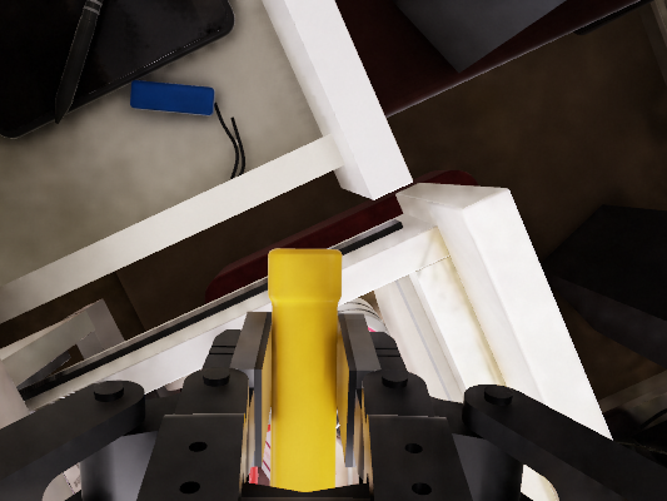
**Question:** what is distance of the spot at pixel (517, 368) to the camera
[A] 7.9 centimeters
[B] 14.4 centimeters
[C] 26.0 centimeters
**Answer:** C

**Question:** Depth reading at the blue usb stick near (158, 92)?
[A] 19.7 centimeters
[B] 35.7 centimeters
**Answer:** B

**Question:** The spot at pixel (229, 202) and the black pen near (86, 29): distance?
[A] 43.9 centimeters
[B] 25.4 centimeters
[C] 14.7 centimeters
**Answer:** C

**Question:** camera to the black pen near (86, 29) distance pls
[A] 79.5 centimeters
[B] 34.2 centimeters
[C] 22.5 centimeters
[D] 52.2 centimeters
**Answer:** B

